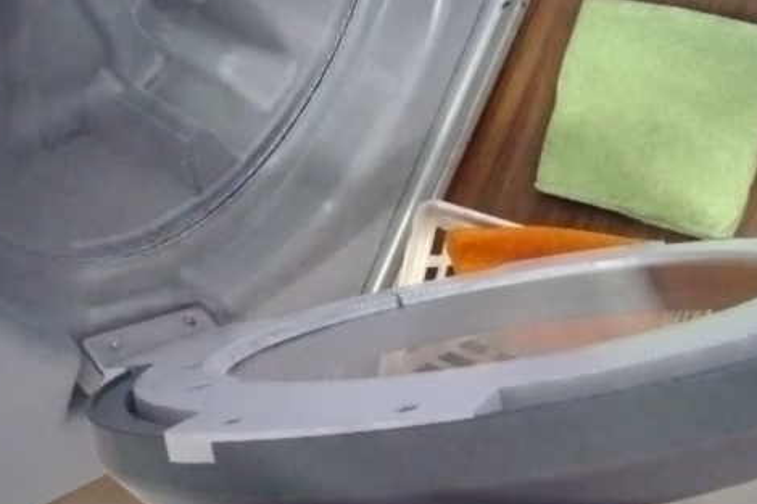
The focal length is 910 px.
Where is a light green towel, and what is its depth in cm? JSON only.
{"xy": [691, 134], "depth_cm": 44.0}
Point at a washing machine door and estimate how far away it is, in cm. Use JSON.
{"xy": [680, 401], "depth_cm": 15.7}
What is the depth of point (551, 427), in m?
0.16
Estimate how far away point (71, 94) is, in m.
0.39
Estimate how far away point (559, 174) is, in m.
0.47
